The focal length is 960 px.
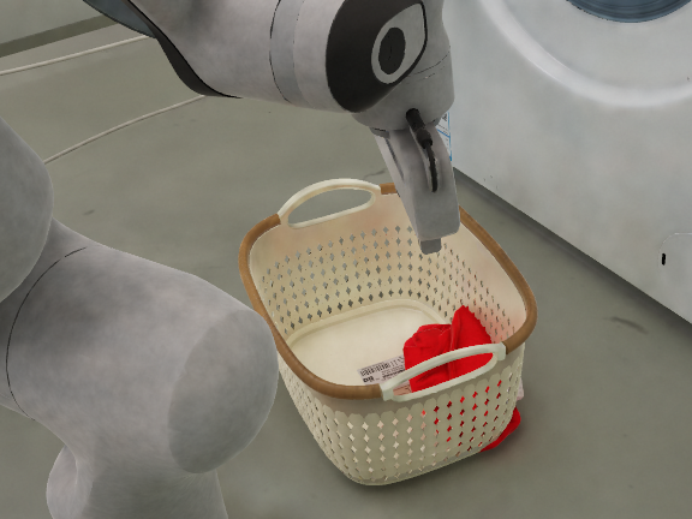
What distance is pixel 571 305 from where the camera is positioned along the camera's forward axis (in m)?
1.07

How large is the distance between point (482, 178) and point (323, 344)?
32.8 cm

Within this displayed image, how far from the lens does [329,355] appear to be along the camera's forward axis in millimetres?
1032

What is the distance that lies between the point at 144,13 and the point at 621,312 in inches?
25.05

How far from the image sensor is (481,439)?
34.90 inches

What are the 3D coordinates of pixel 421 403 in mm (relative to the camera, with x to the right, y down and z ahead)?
(64, 121, 815)

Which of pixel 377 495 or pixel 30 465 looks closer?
pixel 377 495

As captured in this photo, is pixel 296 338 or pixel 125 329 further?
pixel 296 338

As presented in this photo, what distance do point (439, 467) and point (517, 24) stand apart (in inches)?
19.41

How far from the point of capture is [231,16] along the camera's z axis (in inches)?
26.23

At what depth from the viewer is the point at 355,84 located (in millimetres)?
647

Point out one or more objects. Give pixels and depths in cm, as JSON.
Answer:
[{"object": "beige laundry basket", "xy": [333, 375], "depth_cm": 100.7}]

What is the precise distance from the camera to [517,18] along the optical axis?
1.06 metres

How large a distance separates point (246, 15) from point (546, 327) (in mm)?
539

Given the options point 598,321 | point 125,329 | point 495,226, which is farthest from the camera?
point 495,226

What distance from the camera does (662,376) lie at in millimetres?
973

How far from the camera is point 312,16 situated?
63.5cm

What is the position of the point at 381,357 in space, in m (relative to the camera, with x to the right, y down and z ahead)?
(0.038, 0.104, 1.020)
